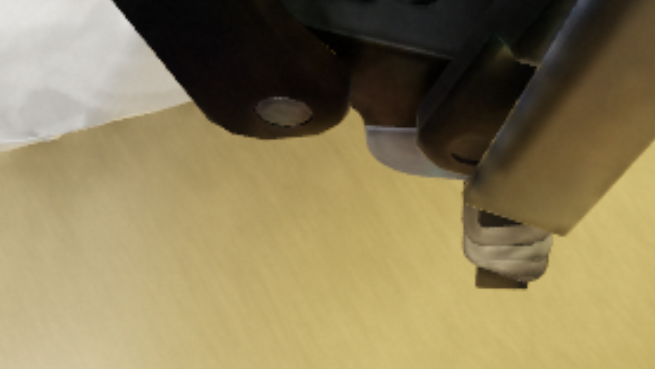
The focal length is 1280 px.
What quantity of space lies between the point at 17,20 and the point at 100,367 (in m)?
0.12

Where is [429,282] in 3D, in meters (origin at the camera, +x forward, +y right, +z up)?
(0.347, 0.028, -0.027)

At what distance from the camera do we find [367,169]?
35.8 cm

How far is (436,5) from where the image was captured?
0.395 ft

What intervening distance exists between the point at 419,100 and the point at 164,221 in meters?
0.25

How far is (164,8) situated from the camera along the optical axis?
10.5 cm

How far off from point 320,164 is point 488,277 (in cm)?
20.6

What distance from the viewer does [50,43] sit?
0.28m

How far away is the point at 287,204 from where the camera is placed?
361 mm

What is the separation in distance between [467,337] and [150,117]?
112mm

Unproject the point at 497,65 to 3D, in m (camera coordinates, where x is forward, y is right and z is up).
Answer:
(0.107, 0.014, 0.010)

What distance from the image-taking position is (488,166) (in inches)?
4.41

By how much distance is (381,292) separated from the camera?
0.35m

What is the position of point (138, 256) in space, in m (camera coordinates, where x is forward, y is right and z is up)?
(0.366, -0.053, -0.020)

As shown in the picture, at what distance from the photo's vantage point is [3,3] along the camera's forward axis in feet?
0.93

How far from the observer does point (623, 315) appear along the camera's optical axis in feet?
1.09
